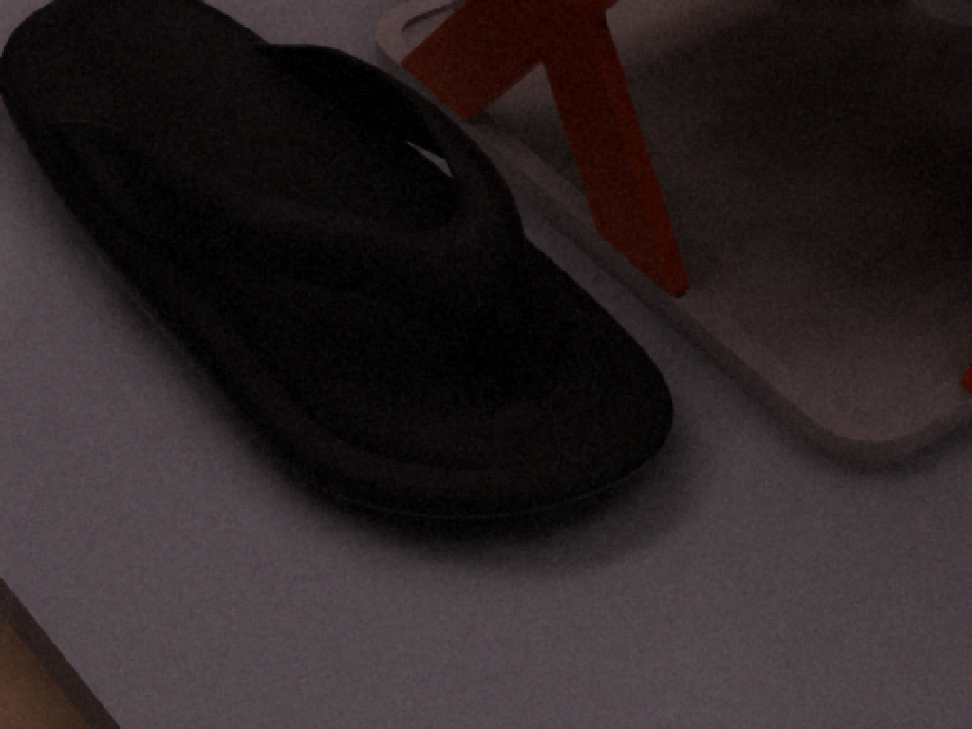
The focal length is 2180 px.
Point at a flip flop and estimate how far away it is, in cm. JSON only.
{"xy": [386, 403], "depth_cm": 63.7}
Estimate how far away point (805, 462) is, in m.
0.656
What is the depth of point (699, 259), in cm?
70.5
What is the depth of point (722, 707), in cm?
58.8
